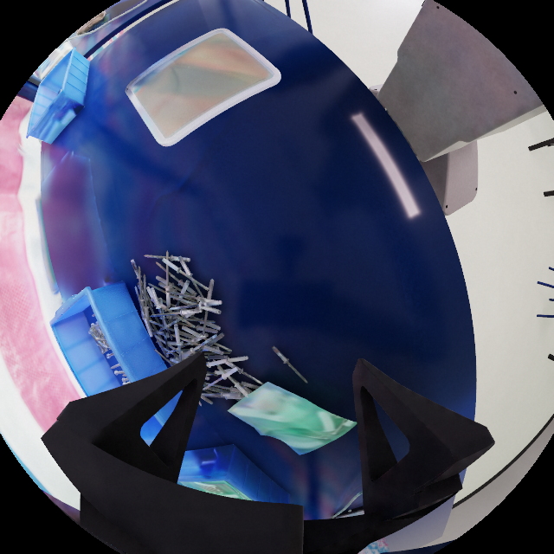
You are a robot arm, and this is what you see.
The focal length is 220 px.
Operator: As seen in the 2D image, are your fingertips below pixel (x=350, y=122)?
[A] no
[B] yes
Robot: B
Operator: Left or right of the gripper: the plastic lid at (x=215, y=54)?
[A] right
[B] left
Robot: B
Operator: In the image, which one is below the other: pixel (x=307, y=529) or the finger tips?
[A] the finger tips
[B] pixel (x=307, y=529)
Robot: B
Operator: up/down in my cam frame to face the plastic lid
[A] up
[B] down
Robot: A
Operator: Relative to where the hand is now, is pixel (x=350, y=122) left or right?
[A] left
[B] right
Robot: B
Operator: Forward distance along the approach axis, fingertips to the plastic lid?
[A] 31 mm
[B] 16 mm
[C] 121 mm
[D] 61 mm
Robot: C
